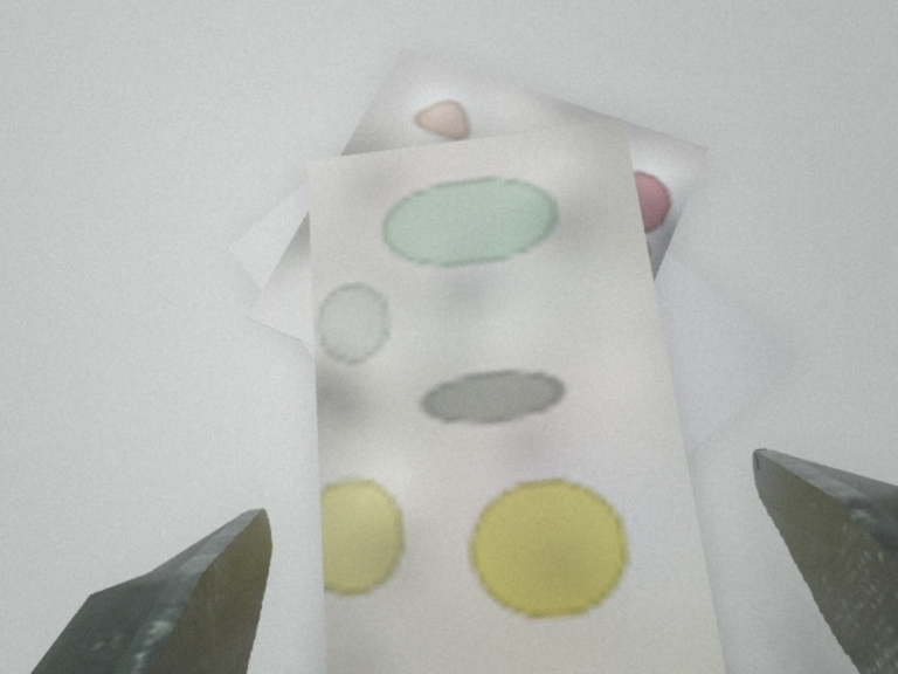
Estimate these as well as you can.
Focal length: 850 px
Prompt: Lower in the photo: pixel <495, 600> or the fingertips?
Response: Pixel <495, 600>.

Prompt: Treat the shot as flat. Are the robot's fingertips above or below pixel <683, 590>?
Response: Above.

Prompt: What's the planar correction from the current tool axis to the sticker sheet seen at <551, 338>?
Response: 0.5 inches right and 0.6 inches up.

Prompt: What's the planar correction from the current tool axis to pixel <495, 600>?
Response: 0.0 inches left and 1.1 inches down.

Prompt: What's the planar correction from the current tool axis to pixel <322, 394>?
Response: 1.4 inches left and 0.2 inches up.

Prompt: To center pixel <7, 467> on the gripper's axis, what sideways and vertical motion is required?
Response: 4.1 inches left and 0.5 inches down.

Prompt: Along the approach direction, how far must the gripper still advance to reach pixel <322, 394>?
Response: 1.4 inches.

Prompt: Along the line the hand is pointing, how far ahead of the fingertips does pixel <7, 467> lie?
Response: 1.5 inches.

